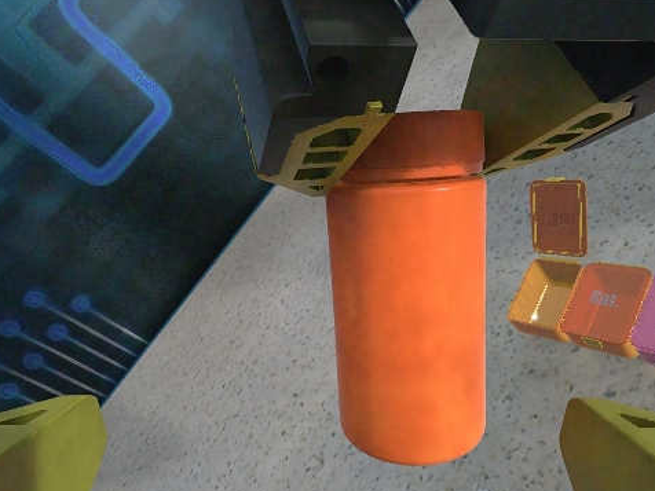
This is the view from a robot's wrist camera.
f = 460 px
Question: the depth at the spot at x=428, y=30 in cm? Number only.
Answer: 57.3

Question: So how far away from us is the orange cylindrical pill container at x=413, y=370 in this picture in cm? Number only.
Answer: 13.9

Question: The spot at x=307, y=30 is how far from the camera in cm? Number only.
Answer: 7.7

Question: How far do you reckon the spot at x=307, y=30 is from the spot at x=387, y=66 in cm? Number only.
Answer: 1.6

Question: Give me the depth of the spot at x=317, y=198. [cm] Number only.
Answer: 49.3

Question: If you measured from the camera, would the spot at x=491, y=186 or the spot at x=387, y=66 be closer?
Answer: spot at x=387, y=66

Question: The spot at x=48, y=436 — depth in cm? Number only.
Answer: 7.9

